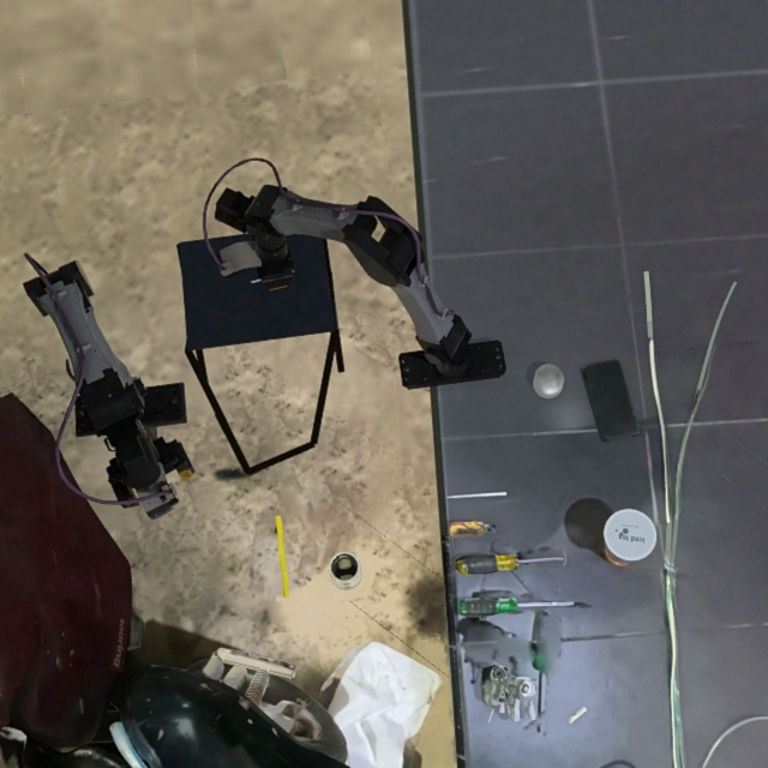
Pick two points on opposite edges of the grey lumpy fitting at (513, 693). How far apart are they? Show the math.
Physical size ≈ 9.4 cm
Endpoints: (481, 693), (534, 693)
Apparent size = 534 - 481 = 53 px
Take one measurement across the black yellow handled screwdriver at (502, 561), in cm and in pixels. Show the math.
Physical size ≈ 19.9 cm
Endpoints: (454, 565), (563, 557)
Apparent size = √((563 - 454)² + (565 - 557)²) = 109 px
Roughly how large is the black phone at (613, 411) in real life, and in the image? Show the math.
Physical size ≈ 15.7 cm
Endpoints: (599, 362), (621, 439)
Apparent size = √((621 - 599)² + (439 - 362)²) = 80 px
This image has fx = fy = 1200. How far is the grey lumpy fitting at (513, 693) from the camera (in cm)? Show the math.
Distance from the camera = focal length · physical size / apparent size = 1200 · 9.4 / 53 = 212.8 cm
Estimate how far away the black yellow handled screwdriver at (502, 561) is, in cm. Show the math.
Distance from the camera = focal length · physical size / apparent size = 1200 · 19.9 / 109 = 219.1 cm
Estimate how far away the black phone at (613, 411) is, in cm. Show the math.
Distance from the camera = focal length · physical size / apparent size = 1200 · 15.7 / 80 = 235.5 cm
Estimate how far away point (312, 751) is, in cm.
187.3
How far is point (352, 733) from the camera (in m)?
2.177
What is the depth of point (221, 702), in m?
1.825
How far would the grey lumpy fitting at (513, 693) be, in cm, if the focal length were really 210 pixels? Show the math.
Distance from the camera = focal length · physical size / apparent size = 210 · 9.4 / 53 = 37.2 cm
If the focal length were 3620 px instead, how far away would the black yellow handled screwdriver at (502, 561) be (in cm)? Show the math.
Distance from the camera = focal length · physical size / apparent size = 3620 · 19.9 / 109 = 660.9 cm
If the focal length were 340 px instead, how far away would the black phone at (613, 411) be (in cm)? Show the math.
Distance from the camera = focal length · physical size / apparent size = 340 · 15.7 / 80 = 66.7 cm
